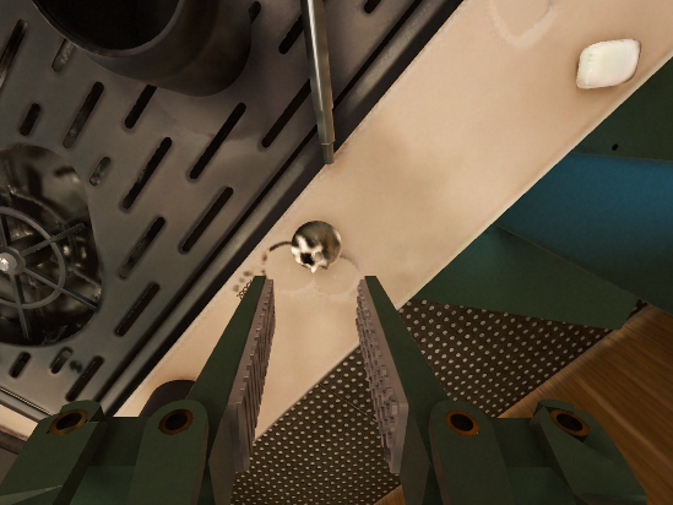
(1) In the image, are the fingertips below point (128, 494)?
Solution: No
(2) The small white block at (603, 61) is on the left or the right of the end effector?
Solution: Right
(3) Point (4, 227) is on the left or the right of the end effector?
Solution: Left
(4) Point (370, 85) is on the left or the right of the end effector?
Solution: Right
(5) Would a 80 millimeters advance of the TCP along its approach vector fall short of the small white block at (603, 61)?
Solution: No
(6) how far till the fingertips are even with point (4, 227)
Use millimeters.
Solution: 54 millimeters
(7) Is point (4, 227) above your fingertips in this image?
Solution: Yes
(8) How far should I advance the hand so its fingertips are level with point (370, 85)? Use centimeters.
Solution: 5.0 centimeters
